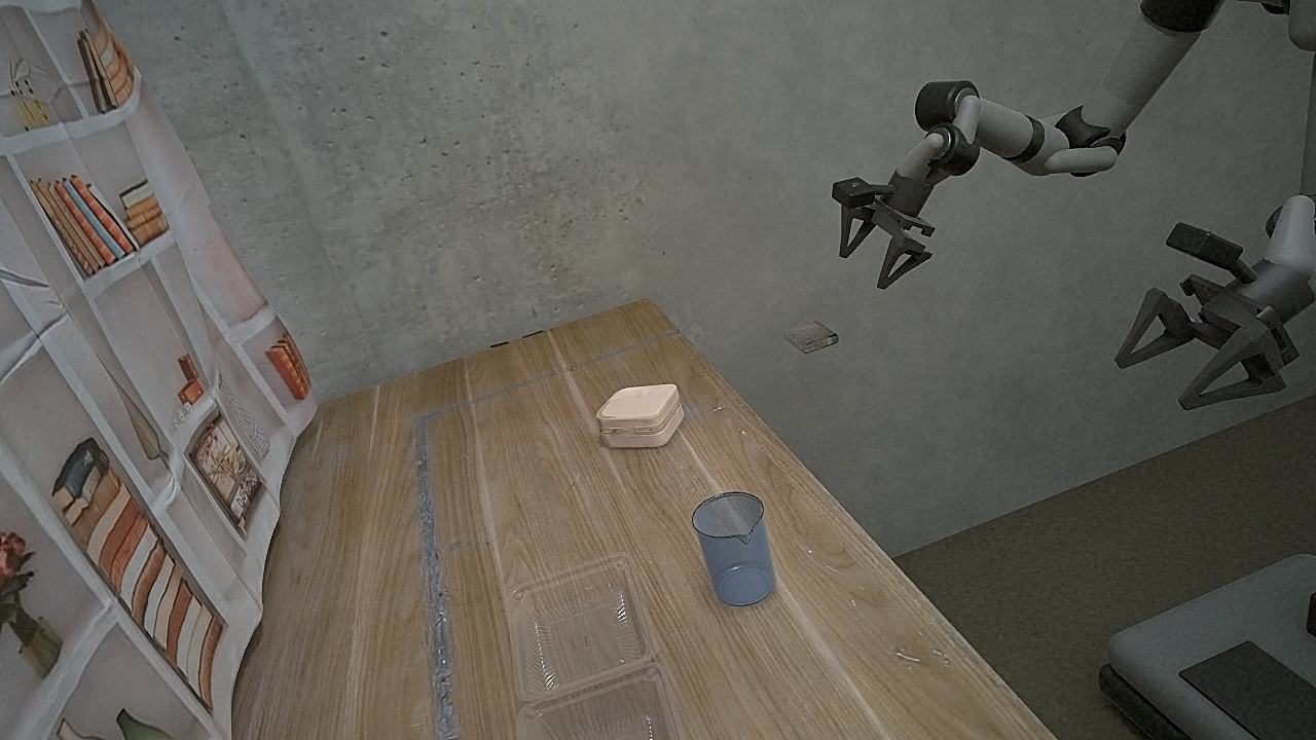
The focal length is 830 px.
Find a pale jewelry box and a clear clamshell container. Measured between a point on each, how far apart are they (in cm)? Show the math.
Pale jewelry box: pixel (643, 428), depth ≈ 114.2 cm
Clear clamshell container: pixel (606, 668), depth ≈ 80.1 cm
Difference in the image plane ≈ 21.1 cm
Depth difference = 114.2 − 80.1 = 34.1 cm
Total distance = √(difference in the image plane² + depth difference²) = √(21.1² + 34.1²) = 40.1 cm
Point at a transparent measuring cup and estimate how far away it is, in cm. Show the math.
Location: (732, 514)
Edge pixels: (724, 493), (744, 607)
Size in the image = √((744 − 724)² + (607 − 493)²) = 116 px
True size ≈ 11.4 cm
Distance from the camera = focal length × true size ÷ size in the image = 830 × 11.4 ÷ 116 = 81.6 cm
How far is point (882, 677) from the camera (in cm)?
72.0
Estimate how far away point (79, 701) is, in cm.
62.8
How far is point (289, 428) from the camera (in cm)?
136.9
